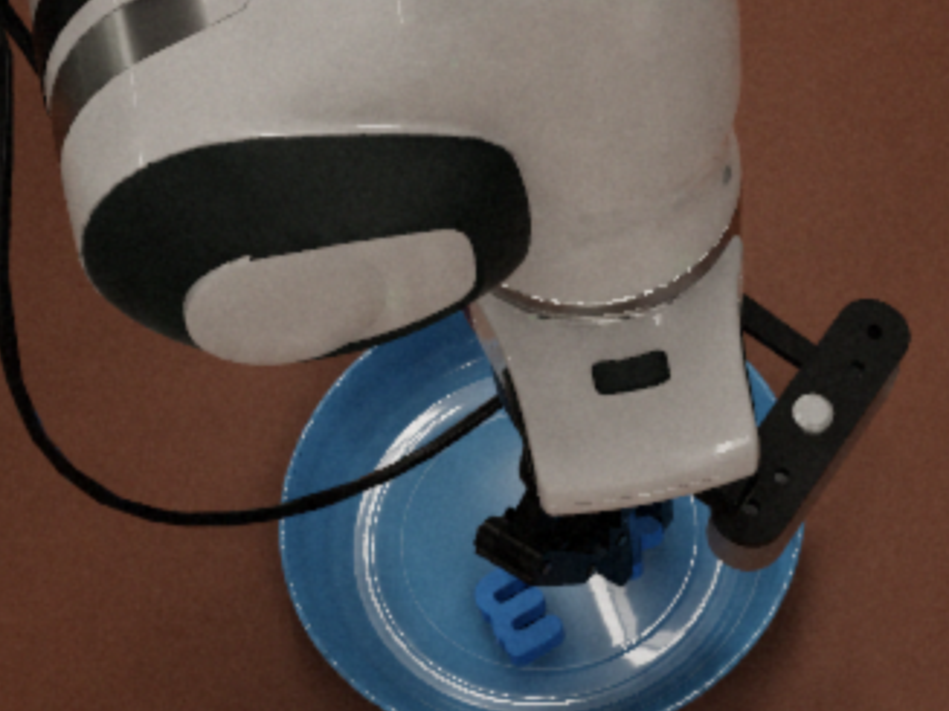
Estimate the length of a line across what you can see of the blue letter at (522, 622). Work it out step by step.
Real span ≈ 3.8 cm
Opposite edges: (490, 573), (545, 655)
Span in pixels = √((545 − 490)² + (655 − 573)²) = 99 px
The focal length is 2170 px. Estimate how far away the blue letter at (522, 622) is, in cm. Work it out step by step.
Distance = focal length × real span / span in pixels = 2170 × 3.8 / 99 = 83.3 cm
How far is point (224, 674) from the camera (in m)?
0.820
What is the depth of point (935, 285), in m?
0.916
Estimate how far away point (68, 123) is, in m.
0.535
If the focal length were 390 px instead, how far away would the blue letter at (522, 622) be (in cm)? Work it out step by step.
Distance = focal length × real span / span in pixels = 390 × 3.8 / 99 = 15.0 cm
